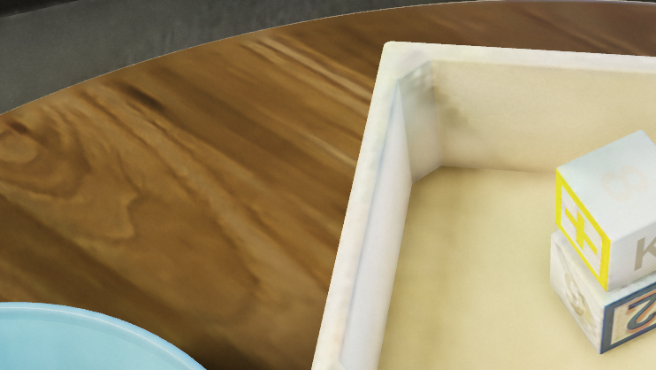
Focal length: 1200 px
<question>I need to know: is the surface at (84, 73) over 230 cm from the camera?</question>
<answer>nope</answer>
<question>From this vantage point, how far off is the alphabet block at pixel (639, 304)?</question>
<answer>About 35.2 cm.</answer>
<question>Tell me how far into the scene the toy block at pixel (596, 211) sits, measured from the camera.</question>
<answer>Roughly 32.7 cm from the viewpoint.</answer>
<question>Given the surface at (484, 99) and the surface at (230, 0), return the one farther from the camera.</question>
<answer>My answer is the surface at (230, 0).</answer>
<question>Determine whether the surface at (553, 259) is located at a distance greater than 20 cm from the camera.</question>
<answer>yep</answer>
<question>how far away is the surface at (140, 18) from the camera in this shot</question>
<answer>I'd say 143.2 cm.</answer>
<question>Are the camera and the surface at (16, 80) separated by more than 70 cm?</question>
<answer>yep</answer>
<question>how far apart the alphabet block at pixel (639, 304) and the toy block at pixel (596, 211)</question>
<answer>Close to 4.1 cm.</answer>
